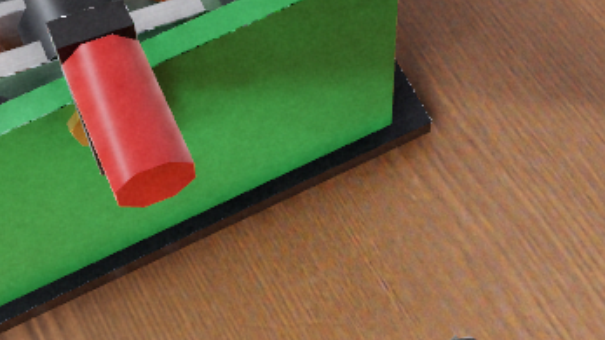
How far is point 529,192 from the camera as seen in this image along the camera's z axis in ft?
0.988

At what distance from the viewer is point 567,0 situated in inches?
12.96

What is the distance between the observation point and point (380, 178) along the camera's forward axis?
0.308 meters

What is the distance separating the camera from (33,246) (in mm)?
261

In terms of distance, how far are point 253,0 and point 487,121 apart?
13.8 centimetres

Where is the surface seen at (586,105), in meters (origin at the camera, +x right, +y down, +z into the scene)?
(0.111, -0.025, 0.312)

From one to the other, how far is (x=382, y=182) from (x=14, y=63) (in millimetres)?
150

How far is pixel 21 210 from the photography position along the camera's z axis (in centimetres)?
23.6

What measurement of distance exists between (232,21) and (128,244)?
119 mm

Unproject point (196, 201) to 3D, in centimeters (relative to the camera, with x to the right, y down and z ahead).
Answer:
(-3.8, 1.1, 28.7)

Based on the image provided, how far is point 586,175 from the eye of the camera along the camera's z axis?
0.302 metres

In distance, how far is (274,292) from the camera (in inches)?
11.64

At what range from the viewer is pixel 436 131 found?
0.313m

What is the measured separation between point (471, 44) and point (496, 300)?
0.105 meters

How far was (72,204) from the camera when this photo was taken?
0.247m

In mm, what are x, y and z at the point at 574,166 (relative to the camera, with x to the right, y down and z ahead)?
(103, -1, 303)
